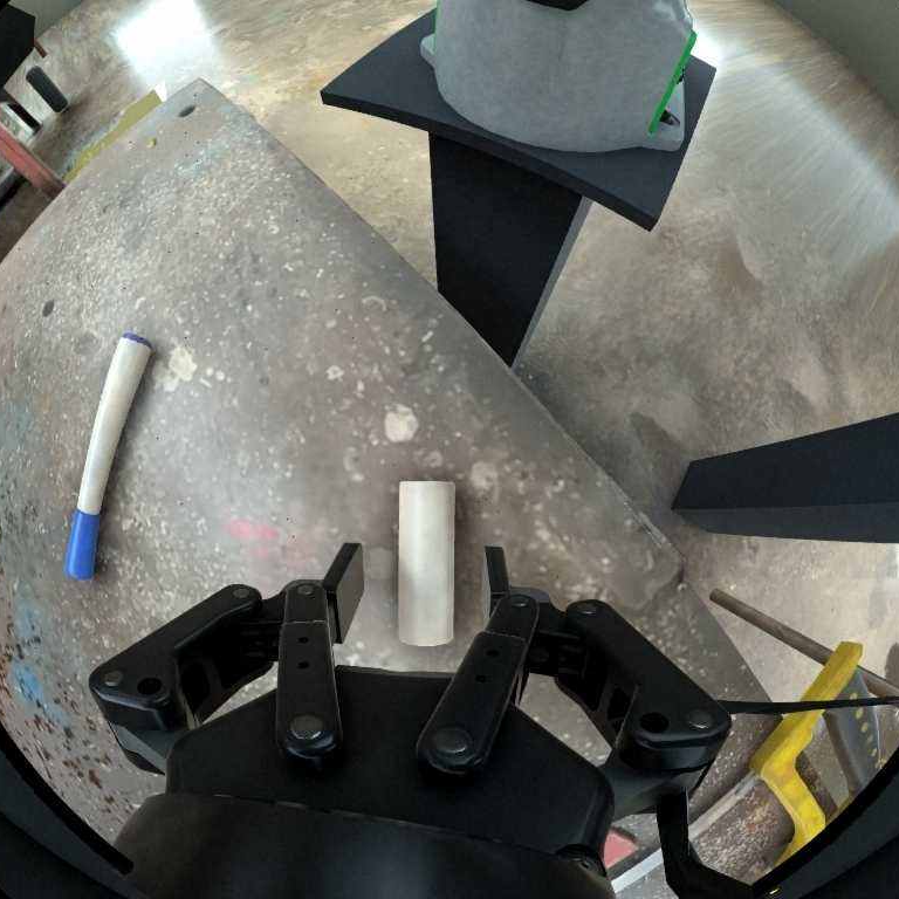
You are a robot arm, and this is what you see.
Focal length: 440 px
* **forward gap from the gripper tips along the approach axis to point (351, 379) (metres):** 0.04
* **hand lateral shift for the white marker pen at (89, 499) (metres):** left 0.18
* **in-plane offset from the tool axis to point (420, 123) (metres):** left 0.01, up 0.23
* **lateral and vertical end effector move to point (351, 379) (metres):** left 0.03, up 0.07
